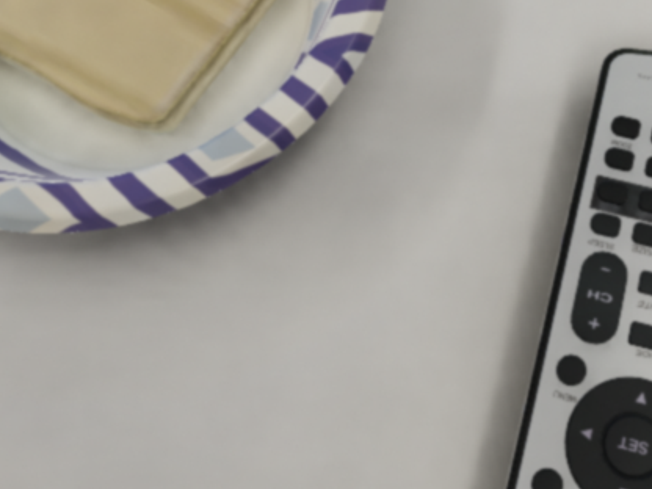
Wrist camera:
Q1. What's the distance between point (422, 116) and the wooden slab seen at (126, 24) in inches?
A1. 3

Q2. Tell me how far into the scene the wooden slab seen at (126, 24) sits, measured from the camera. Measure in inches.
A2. 10

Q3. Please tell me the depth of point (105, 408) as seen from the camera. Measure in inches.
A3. 9

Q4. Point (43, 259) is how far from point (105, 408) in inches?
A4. 2

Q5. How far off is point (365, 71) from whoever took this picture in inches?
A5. 10

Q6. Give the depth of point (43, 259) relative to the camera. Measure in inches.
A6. 10

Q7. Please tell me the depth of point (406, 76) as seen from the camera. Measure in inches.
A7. 10

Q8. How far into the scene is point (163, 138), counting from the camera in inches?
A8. 10

